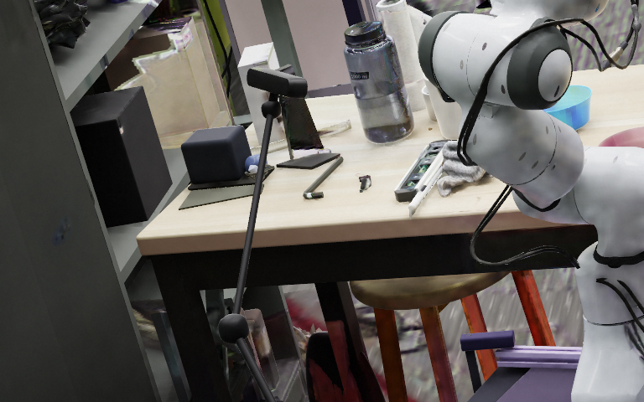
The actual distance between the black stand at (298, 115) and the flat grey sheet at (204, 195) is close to 0.22 m.
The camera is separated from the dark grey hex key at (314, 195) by 3.73 m.
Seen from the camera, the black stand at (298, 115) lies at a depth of 3.89 m.
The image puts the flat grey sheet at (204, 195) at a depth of 3.88 m.
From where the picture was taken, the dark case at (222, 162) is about 3.89 m away.
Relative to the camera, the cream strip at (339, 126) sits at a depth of 4.01 m.
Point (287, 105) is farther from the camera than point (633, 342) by 0.75 m.
